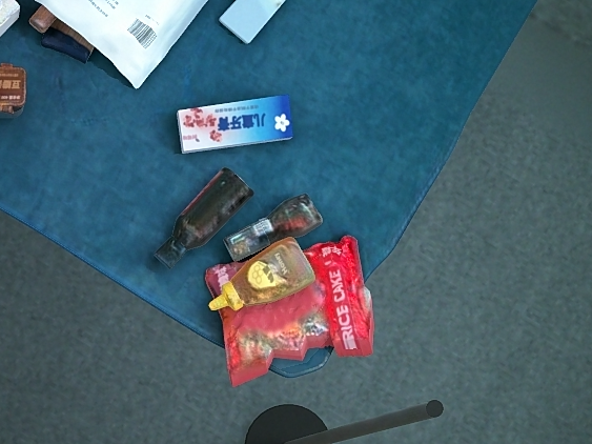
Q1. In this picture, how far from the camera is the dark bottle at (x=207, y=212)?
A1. ~4.43 metres

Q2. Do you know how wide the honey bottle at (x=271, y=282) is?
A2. ~0.07 metres

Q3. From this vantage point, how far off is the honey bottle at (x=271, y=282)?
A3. ~4.41 metres

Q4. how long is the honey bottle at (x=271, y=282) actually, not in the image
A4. ~0.11 metres

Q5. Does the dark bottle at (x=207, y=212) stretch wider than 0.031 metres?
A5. yes

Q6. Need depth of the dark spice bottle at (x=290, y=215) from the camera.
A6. ~4.44 metres

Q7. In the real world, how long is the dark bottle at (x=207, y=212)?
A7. ~0.12 metres

